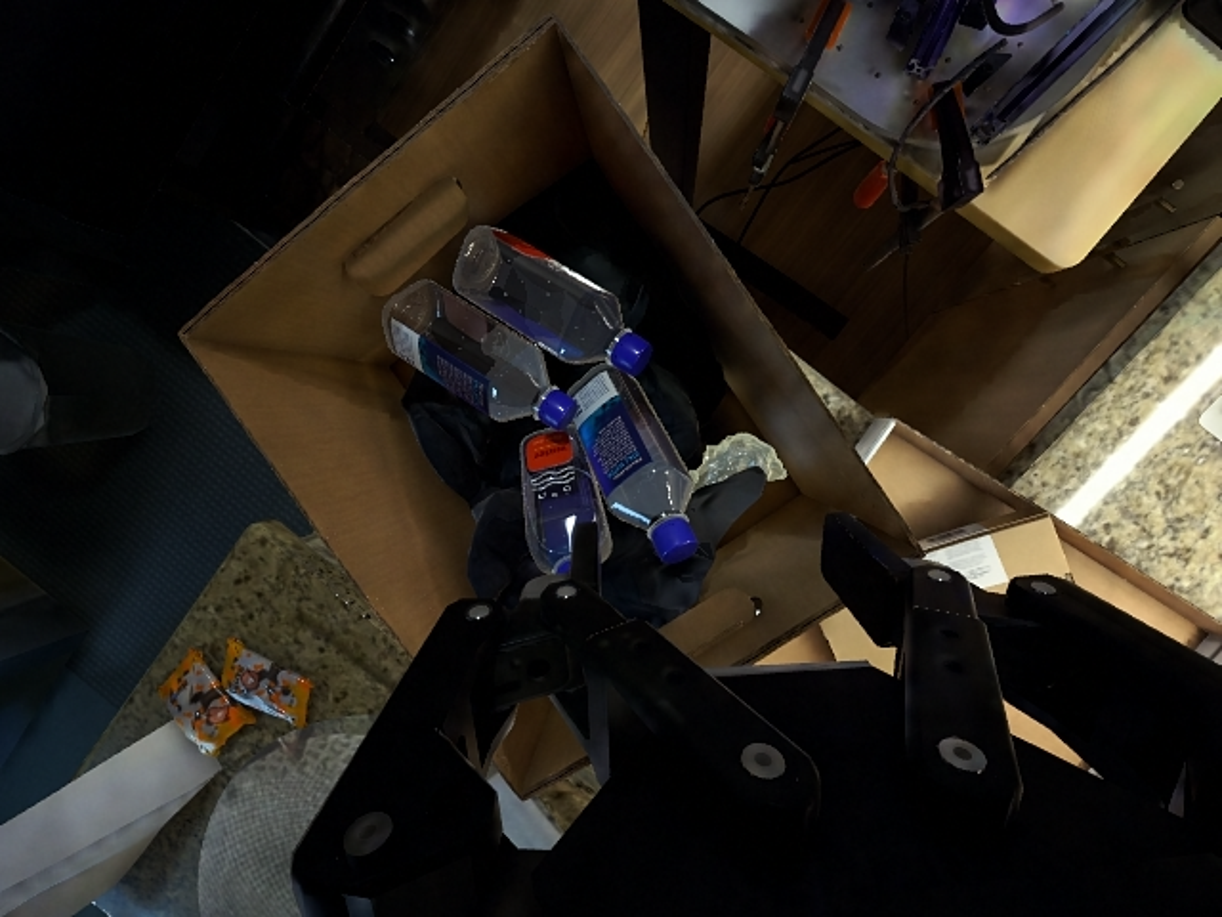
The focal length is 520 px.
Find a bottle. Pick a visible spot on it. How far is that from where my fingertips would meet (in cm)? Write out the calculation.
Where the fingertips would meet: at (705, 536), depth: about 16.8 cm
Bottle: at (501, 279), depth: about 41.8 cm
Ahead = object depth - fingertip depth = 41.8 - 16.8 = 25.0 cm
Right of the fingertips: about -11.9 cm
Down from the fingertips: about -16.8 cm
Straight-line distance = sqrt(ahead^2 + right^2 + down^2) = sqrt(25.0^2 + (-11.9)^2 + (-16.8)^2) = 32.4 cm
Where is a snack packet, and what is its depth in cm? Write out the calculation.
Pixel: (186, 705)
Edge pixels: (173, 671), (229, 735)
Size in pixels = sqrt((229 - 173)^2 + (735 - 671)^2) = 85 px
Real size: about 8.7 cm
Depth = focal length * real size / size in pixels = 520 * 8.7 / 85 = 53.2 cm
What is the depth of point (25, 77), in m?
0.707
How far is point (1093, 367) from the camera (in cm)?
60.6
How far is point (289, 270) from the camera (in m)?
0.349
